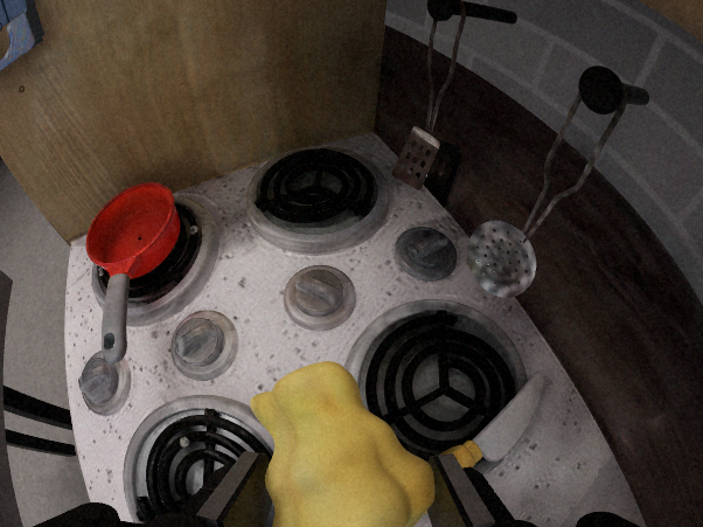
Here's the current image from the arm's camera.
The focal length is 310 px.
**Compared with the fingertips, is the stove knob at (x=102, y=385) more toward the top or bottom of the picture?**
Top.

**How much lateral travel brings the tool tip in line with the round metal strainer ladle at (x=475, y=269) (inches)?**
2.9 inches to the right.

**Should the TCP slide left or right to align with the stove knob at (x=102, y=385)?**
Left.

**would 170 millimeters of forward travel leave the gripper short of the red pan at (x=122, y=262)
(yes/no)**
No.

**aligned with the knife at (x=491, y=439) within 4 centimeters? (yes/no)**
No.

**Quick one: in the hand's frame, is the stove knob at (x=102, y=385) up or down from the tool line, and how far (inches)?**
0.5 inches down.

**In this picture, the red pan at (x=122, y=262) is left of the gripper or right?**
Left.

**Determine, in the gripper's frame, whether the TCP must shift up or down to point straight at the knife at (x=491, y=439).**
Down.

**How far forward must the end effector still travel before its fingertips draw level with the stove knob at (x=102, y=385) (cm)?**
9.0 centimeters.

